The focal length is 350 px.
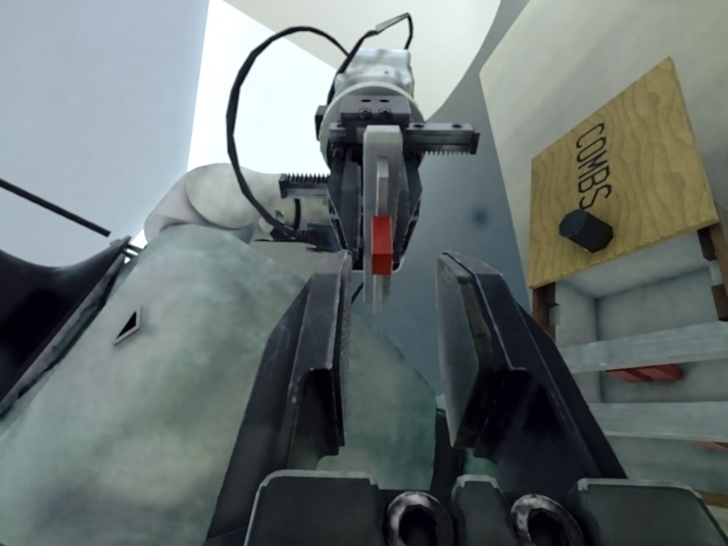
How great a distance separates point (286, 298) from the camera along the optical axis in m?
0.26

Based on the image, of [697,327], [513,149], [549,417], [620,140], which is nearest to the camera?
[549,417]

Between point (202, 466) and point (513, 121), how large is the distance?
1.546 feet

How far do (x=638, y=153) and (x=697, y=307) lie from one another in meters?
0.09

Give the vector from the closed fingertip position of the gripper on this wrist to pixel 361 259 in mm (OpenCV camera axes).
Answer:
(-11, -6, 130)

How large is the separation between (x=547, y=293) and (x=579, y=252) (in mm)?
34

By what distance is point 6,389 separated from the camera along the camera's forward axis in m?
0.18

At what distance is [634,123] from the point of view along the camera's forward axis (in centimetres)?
19.6

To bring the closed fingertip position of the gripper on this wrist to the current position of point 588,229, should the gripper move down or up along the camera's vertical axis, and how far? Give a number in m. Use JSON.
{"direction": "up", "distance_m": 0.020}

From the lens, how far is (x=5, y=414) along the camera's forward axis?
0.18 metres

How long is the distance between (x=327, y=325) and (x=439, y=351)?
0.128ft

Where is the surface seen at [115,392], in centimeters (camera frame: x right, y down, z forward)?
(-13.2, 6.3, 18.3)

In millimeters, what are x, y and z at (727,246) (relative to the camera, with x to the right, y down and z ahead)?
(143, -11, 136)

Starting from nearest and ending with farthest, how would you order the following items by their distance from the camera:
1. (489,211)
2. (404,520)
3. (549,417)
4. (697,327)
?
(404,520) → (549,417) → (697,327) → (489,211)

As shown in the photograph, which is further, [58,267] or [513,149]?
[513,149]

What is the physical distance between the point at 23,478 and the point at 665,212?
0.32 metres

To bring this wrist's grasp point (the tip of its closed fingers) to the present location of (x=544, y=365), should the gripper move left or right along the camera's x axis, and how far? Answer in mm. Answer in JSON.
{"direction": "right", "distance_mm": 19}

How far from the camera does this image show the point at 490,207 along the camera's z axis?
1913mm

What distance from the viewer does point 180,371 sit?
199 mm

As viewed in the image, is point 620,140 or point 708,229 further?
point 620,140

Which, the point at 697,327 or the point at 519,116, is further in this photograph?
the point at 519,116

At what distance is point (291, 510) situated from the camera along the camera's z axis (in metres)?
0.03

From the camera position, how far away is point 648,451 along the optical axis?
0.17 meters

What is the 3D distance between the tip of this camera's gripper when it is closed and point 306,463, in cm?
6.2

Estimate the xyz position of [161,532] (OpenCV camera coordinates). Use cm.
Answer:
(-10.5, 13.4, 17.8)

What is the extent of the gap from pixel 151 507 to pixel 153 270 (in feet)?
0.44

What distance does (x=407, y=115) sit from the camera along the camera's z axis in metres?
0.17
